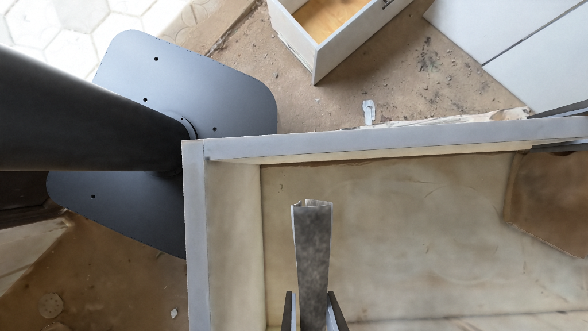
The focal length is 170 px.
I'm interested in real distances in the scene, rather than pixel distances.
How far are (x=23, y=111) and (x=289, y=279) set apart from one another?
1.454 ft

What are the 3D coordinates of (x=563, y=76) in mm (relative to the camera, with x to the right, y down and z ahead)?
(1207, -400, 768)

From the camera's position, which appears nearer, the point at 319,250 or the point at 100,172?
the point at 319,250

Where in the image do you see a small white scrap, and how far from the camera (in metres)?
(367,110), 0.919 metres

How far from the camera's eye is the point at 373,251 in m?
0.351

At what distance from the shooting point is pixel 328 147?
14.3cm

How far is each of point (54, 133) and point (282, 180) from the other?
322mm

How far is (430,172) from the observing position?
35.7 centimetres

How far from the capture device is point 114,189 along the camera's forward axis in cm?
50.4

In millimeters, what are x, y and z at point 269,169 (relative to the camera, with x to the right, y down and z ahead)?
(-52, 9, 358)

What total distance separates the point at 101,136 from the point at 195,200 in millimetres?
268

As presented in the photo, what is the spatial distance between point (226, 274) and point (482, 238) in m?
0.489

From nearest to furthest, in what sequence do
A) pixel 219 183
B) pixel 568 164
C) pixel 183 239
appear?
pixel 219 183, pixel 568 164, pixel 183 239

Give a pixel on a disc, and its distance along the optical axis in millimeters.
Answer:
(47, 307), 878 millimeters

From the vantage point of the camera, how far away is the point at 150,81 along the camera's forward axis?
0.515 meters

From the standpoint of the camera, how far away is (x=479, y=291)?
0.348 meters

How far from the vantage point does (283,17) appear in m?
0.771

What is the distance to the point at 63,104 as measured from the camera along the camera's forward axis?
223mm

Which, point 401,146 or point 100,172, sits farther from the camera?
point 100,172
